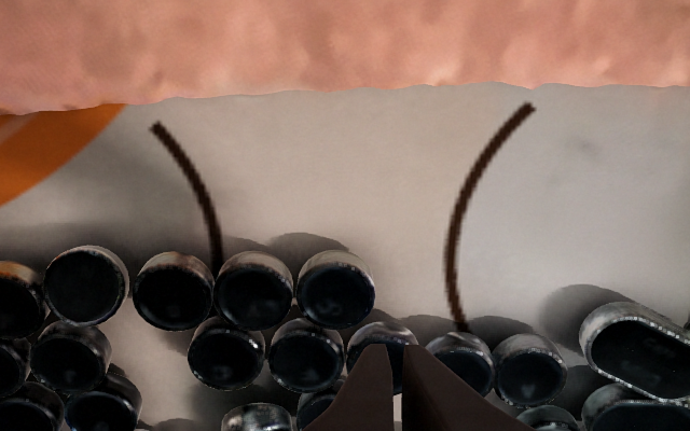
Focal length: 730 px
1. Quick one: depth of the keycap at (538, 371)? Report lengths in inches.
It's about 6.4 inches away.
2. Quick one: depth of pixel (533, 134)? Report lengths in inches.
It's about 5.8 inches away.
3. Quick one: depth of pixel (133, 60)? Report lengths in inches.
It's about 5.5 inches away.
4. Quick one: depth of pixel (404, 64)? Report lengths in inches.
It's about 5.5 inches away.
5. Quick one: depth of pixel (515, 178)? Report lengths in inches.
It's about 6.0 inches away.
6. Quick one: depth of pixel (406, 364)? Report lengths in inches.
It's about 4.4 inches away.
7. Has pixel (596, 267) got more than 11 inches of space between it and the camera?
No.
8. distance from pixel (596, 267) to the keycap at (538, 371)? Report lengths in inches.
Around 1.0 inches, point to point.
